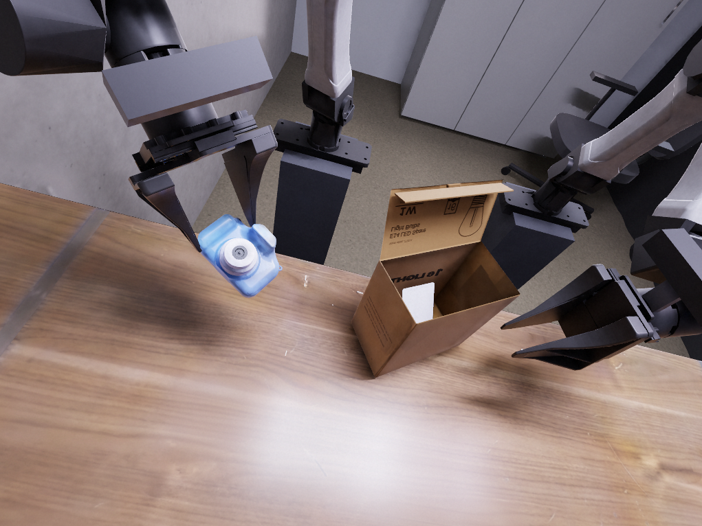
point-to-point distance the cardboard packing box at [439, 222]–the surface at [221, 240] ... 0.240 meters.
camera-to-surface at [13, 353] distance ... 0.399 meters.
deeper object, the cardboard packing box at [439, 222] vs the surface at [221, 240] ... The cardboard packing box at [439, 222].
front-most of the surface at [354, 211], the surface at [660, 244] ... The surface at [660, 244].
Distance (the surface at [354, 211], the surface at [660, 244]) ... 1.600 meters.
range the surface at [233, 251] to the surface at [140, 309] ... 0.214 meters.
